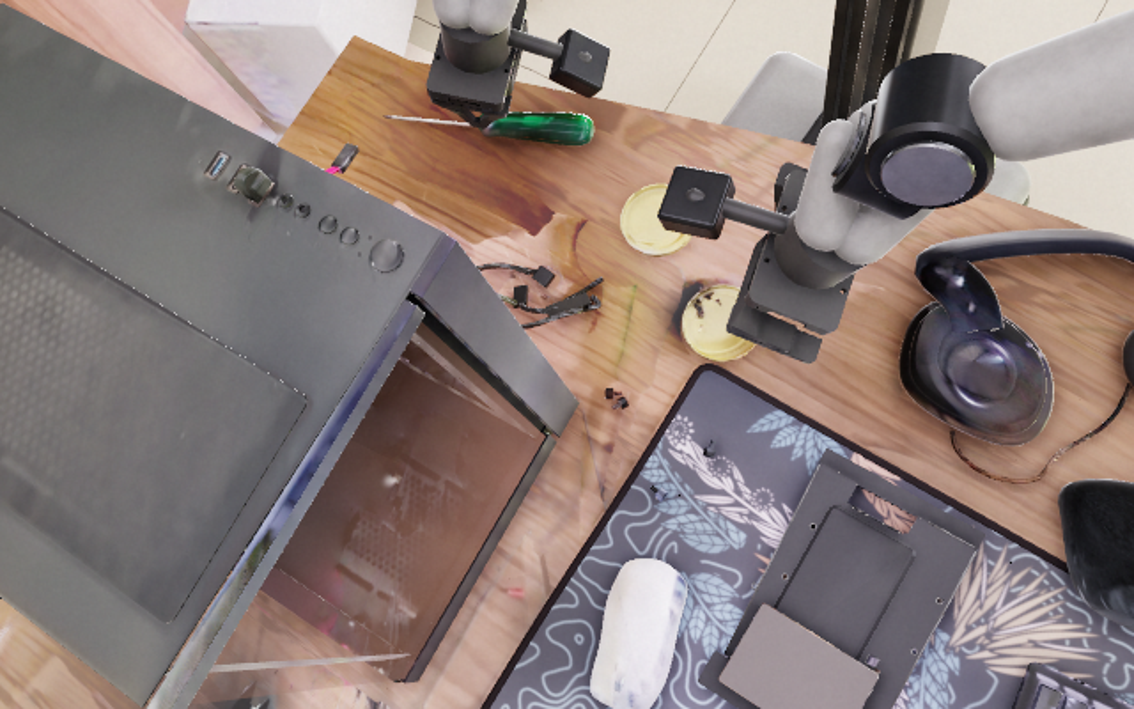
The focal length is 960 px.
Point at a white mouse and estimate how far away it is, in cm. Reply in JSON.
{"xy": [631, 651], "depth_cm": 74.8}
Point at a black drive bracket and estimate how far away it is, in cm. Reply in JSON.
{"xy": [851, 562], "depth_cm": 75.8}
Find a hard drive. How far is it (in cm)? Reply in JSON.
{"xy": [801, 660], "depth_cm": 74.2}
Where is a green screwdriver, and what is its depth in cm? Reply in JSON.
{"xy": [567, 132], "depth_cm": 90.5}
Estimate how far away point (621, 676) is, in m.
0.749
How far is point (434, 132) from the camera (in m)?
0.960
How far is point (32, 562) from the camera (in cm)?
49.1
